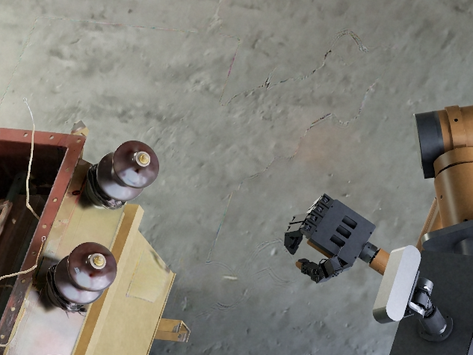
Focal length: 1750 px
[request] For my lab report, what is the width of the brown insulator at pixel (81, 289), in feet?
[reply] I'd say 0.6 ft.
